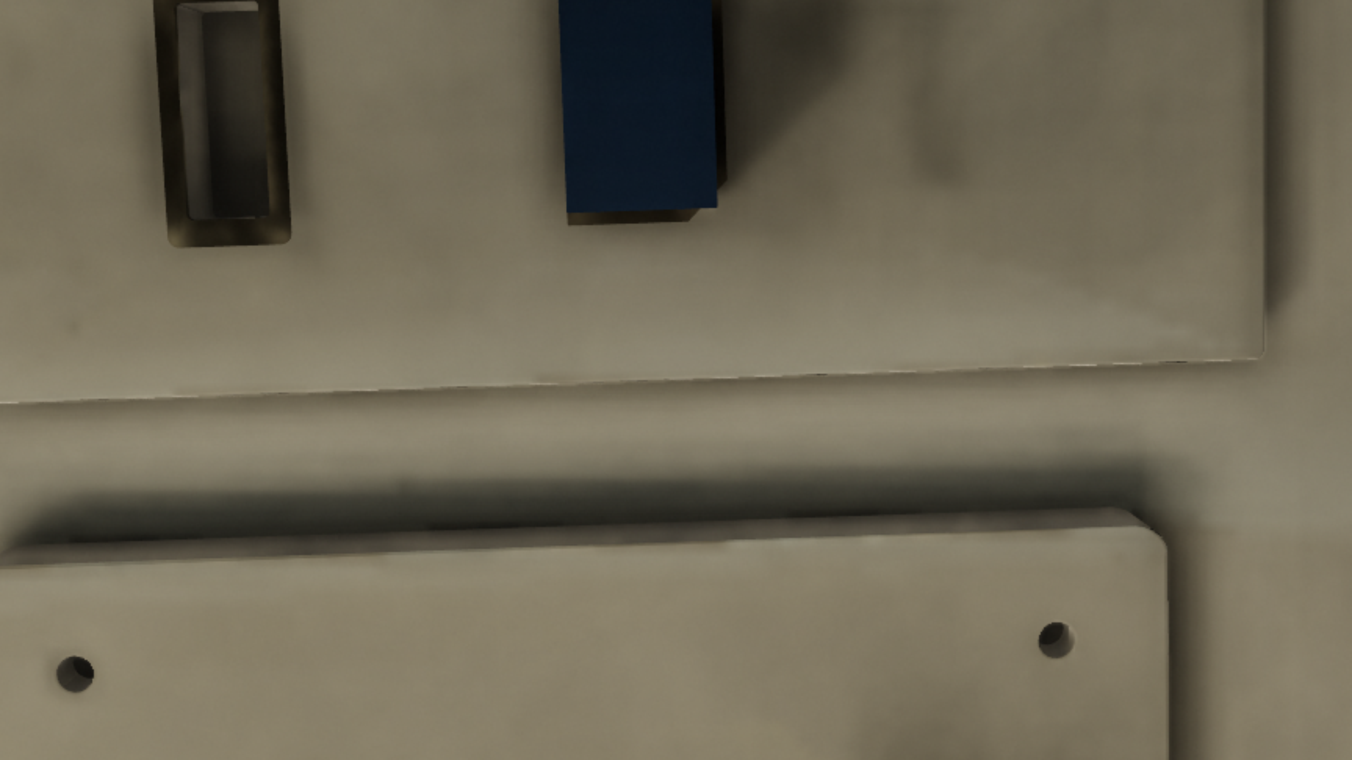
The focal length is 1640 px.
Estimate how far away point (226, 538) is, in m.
0.158
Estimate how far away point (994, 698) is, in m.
0.151
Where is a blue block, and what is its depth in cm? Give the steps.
Location: (620, 36)
Endpoints: (561, 78), (713, 73)
Size in pixels = sqrt((713 - 561)^2 + (78 - 73)^2) = 152 px
Physical size: about 1.2 cm
Depth = focal length * physical size / size in pixels = 1640 * 1.2 / 152 = 12.9 cm
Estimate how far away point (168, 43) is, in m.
0.145
